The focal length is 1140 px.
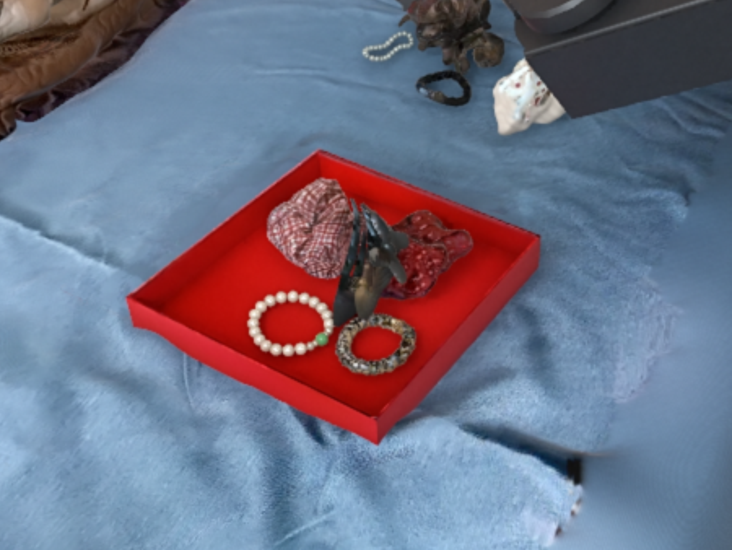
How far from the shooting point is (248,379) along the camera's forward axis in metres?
0.871

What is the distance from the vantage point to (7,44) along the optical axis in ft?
3.835

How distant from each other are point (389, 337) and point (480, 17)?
444mm

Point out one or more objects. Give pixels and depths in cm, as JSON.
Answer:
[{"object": "red checked scrunchie", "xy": [306, 228], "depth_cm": 94.8}, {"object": "pearl bracelet", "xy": [278, 298], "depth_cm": 93.1}, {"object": "dark hair clip", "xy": [391, 243], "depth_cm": 90.0}, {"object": "dark scrunchie", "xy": [448, 23], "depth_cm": 117.4}, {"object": "black hair tie", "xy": [428, 77], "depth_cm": 117.6}, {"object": "leopard print hair tie", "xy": [344, 337], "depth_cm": 89.0}]

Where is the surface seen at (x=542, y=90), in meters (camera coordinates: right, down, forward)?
(0.167, -0.175, 1.078)

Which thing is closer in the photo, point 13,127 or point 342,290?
point 342,290

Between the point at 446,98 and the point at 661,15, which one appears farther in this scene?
the point at 446,98

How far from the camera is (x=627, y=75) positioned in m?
0.716

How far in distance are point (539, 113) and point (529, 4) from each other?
38.2 cm

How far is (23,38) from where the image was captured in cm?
119.3

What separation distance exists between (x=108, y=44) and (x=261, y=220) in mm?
352

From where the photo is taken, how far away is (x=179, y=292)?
0.954 meters

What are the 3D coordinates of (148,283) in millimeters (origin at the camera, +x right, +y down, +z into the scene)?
(-174, 7, 922)

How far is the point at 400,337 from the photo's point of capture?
0.901 m

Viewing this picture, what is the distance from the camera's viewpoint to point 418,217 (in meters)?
0.960

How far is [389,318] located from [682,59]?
0.322 m

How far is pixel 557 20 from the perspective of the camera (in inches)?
27.74
